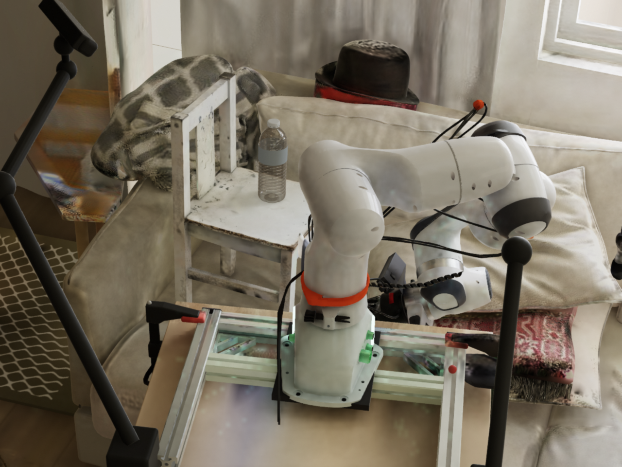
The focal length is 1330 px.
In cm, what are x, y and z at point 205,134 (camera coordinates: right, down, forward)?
(-23.7, -22.3, 298.1)

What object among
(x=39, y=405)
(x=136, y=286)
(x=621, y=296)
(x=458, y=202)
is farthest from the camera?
(x=39, y=405)

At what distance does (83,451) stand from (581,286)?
1.226 meters

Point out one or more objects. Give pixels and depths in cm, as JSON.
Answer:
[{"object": "grey patterned blanket", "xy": [177, 93], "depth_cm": 326.0}, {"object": "white chair", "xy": [229, 211], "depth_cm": 298.7}, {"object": "clear plastic bottle", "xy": [273, 188], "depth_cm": 300.4}]

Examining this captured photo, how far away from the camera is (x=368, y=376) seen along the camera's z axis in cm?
234.5

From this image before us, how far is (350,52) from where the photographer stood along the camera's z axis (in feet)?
10.597

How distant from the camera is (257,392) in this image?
2378 mm

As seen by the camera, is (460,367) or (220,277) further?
(220,277)

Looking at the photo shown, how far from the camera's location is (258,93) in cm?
329.9

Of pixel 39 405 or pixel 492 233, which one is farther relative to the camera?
pixel 39 405

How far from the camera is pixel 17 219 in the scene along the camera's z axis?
2.199 m

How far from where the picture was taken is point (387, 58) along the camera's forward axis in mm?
3243

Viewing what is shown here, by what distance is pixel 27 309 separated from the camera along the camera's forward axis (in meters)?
3.691

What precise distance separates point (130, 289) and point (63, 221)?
3.455 feet

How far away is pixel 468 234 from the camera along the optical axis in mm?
3059

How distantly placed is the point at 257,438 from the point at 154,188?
108.7 cm

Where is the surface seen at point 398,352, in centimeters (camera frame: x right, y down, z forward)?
(16.1, 22.0, 245.8)

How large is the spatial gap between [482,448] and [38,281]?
1875 millimetres
